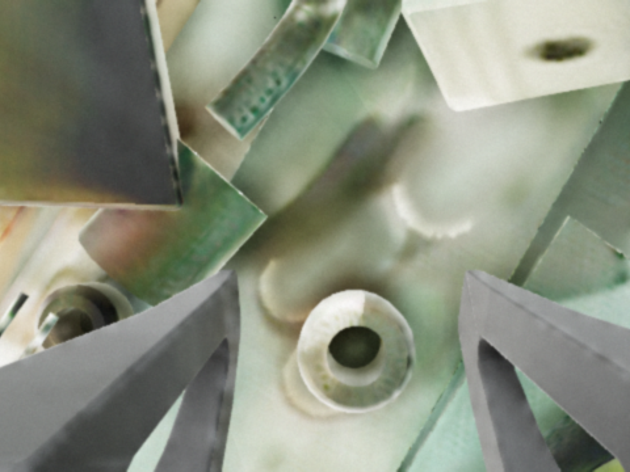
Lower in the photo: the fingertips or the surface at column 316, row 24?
the fingertips
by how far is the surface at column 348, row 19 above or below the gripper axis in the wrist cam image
up 49 mm
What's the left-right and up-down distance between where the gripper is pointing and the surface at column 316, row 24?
left 7 mm; up 50 mm
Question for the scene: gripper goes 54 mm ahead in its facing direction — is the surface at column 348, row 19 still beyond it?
no
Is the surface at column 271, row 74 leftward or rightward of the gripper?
left
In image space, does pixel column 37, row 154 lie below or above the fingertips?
above
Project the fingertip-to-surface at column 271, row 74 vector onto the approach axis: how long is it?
14 mm
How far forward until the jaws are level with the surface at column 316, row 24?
20 mm
